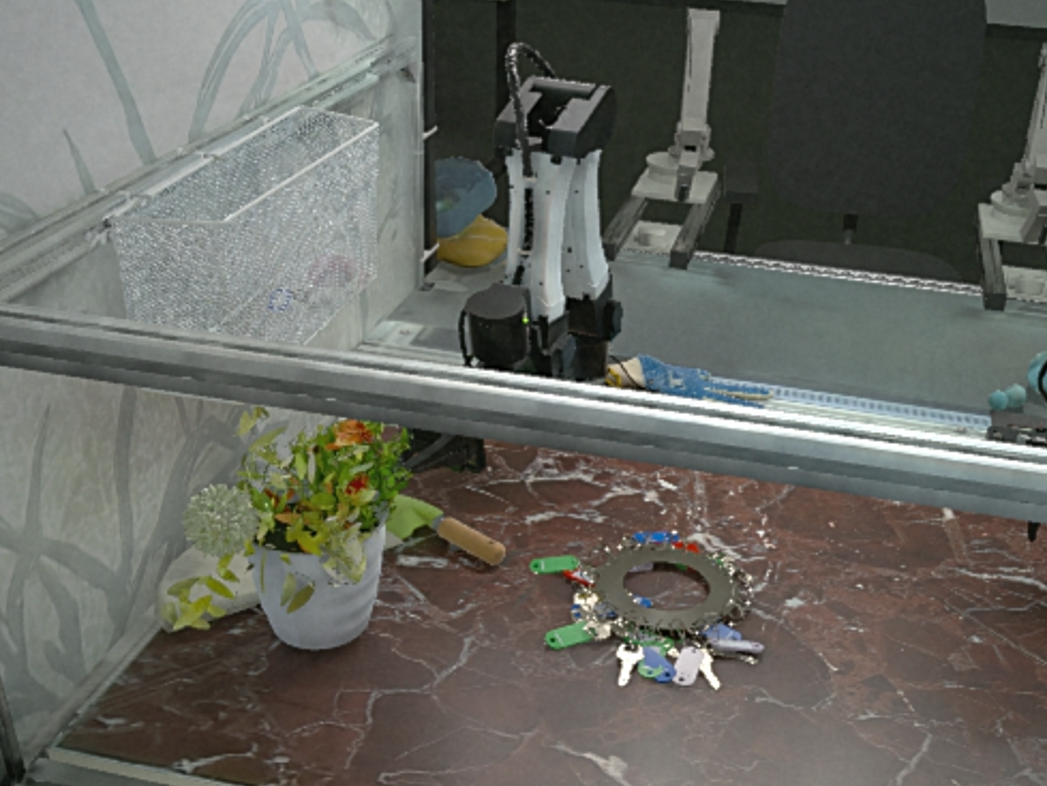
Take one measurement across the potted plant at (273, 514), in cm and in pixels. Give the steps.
Physical size ≈ 16.2 cm
Edges: (199, 492), (382, 547)
Size in the image = √((382 - 199)² + (547 - 492)²) = 191 px
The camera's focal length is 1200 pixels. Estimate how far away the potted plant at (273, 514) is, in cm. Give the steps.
Distance from the camera = focal length · physical size / size in the image = 1200 · 16.2 / 191 = 101.8 cm
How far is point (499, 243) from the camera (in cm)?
192.6
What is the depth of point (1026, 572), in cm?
124.5
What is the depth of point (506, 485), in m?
1.342
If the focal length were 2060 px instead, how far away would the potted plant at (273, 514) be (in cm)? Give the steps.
Distance from the camera = focal length · physical size / size in the image = 2060 · 16.2 / 191 = 174.7 cm
